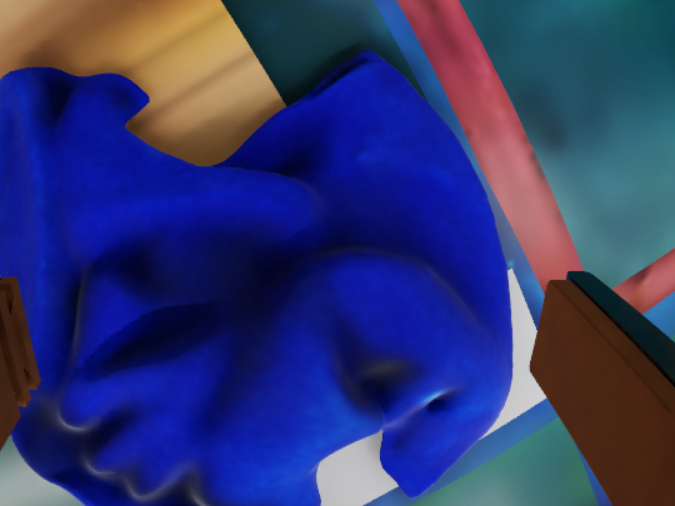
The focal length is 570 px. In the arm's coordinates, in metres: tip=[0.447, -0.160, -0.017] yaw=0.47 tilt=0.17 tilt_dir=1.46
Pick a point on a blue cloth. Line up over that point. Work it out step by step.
Blue cloth: pixel (389, 281)
Where the gripper would land: (260, 245)
Error right in the image ≈ 0.024 m
Error up in the image ≈ -0.006 m
Image right, in the arm's axes = (cos(yaw), sin(yaw)) = (cos(0.47), sin(0.47)) = (0.892, 0.453)
Image up, in the arm's axes = (-sin(yaw), cos(yaw)) = (-0.453, 0.892)
Move = error right · image right + error up · image up = 0.024 · (0.892, 0.453) + (-0.006) · (-0.453, 0.892) = (0.024, 0.006) m
New position = tip + move = (0.447, -0.160) + (0.024, 0.006) = (0.471, -0.154) m
Length of the move = √(0.024² + 0.006²) = 0.025 m
Lined up to begin with (within 0.02 m)? 0.025 ≥ 0.02, so no
